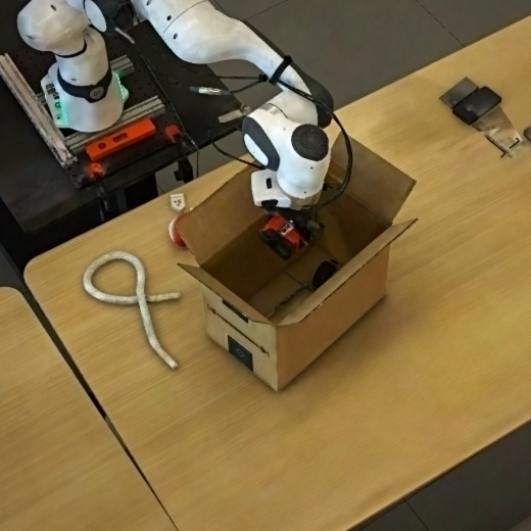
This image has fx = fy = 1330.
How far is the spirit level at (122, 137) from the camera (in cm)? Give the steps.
True span ≈ 16.9 cm
Edge pixels: (87, 154), (153, 124)
Span in the image = √((153 - 87)² + (154 - 124)²) = 72 px
Distance from the camera = focal length × true span / span in the image = 1330 × 16.9 / 72 = 312.2 cm
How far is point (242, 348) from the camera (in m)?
2.709
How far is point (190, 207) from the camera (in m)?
3.009
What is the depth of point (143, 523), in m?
2.563
